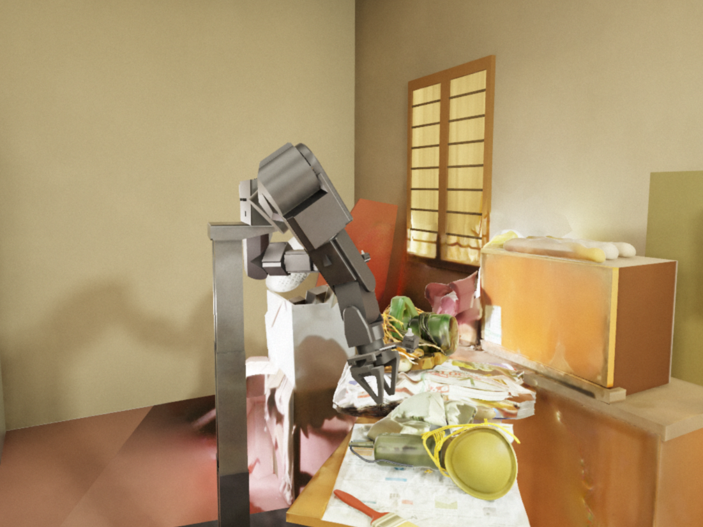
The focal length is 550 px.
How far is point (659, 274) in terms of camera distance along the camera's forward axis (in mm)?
1563

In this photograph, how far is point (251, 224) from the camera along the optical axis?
141.4 centimetres

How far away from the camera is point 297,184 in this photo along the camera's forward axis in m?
0.96

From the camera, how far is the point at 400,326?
5.071ft

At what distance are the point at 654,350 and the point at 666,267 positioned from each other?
24.3 centimetres

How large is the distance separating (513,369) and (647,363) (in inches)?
15.57

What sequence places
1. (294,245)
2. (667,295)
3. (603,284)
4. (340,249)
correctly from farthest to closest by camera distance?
(294,245)
(667,295)
(603,284)
(340,249)

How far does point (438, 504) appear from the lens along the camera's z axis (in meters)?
1.09

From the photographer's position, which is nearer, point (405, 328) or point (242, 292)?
point (242, 292)

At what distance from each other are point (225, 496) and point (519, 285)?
1.10 meters

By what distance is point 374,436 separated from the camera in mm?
1358

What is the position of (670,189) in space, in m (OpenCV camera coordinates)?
(0.985, -0.228, 1.691)

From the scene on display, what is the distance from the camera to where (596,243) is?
1.65 metres

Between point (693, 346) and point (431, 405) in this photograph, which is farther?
point (693, 346)

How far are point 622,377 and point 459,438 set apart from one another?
0.67m

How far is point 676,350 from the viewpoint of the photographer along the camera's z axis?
66.92 inches

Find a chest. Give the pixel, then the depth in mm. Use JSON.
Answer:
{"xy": [563, 322], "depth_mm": 1630}

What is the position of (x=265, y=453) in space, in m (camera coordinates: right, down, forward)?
(-0.415, 0.918, 2.681)
